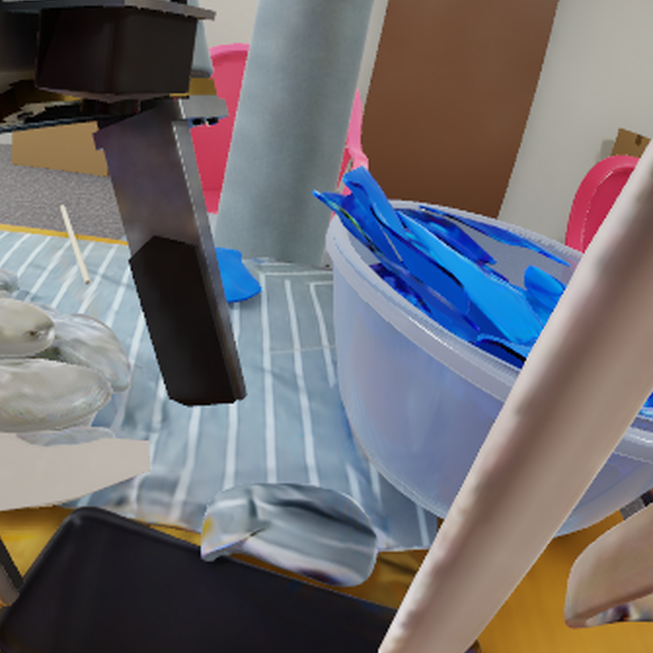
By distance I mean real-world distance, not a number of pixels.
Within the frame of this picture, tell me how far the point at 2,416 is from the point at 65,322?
75 millimetres

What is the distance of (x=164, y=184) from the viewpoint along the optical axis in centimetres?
15.7

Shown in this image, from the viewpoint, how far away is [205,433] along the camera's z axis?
257 mm

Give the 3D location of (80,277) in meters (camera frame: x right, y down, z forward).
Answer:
(-0.173, -0.036, 0.364)

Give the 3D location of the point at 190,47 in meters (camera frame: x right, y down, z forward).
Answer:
(-0.025, -0.055, 0.097)

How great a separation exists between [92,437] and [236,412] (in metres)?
0.083

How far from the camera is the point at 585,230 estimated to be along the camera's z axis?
96.5cm

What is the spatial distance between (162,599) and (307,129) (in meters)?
0.659

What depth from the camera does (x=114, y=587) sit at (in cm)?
16.5

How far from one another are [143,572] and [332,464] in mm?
111

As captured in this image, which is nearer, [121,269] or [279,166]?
[121,269]

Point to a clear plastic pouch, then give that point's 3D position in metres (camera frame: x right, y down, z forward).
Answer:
(53, 392), at (-0.114, 0.027, 0.210)

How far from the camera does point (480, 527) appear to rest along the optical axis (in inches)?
2.03

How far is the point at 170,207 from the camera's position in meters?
0.159

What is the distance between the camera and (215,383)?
0.567 feet

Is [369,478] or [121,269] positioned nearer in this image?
[369,478]

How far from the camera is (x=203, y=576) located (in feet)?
0.591

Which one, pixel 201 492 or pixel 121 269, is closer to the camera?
pixel 201 492
